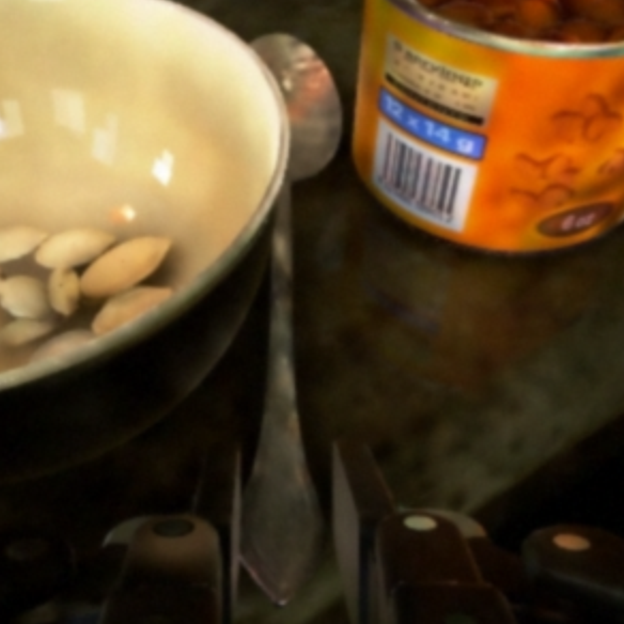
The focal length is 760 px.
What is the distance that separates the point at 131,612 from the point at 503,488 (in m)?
0.125

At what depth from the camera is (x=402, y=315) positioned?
190 millimetres

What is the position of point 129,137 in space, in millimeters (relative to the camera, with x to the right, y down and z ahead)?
(-45, -43, 182)

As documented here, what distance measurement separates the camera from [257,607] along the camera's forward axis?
0.150 metres

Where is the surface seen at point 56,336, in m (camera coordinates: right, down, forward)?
(-0.057, 0.005, 0.167)

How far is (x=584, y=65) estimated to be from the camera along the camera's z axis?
159mm

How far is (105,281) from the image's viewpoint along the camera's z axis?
0.562ft

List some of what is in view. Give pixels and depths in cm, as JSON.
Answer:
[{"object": "opened tin can", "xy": [441, 112], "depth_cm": 17.7}, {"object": "seed", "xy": [86, 240], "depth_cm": 18.0}, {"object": "silver spoon", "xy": [272, 516], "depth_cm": 15.0}]

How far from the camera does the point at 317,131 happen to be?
0.230m

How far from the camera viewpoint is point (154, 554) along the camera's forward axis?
0.315 feet

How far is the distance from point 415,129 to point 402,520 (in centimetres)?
10.9

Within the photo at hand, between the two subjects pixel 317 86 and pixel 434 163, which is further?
pixel 317 86

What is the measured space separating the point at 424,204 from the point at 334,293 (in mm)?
34

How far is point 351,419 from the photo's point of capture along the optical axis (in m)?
0.170

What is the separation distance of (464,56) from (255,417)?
9.2 centimetres

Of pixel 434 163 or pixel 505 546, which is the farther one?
pixel 505 546

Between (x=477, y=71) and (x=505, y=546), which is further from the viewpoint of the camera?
(x=505, y=546)

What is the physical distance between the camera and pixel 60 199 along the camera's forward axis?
7.37 inches
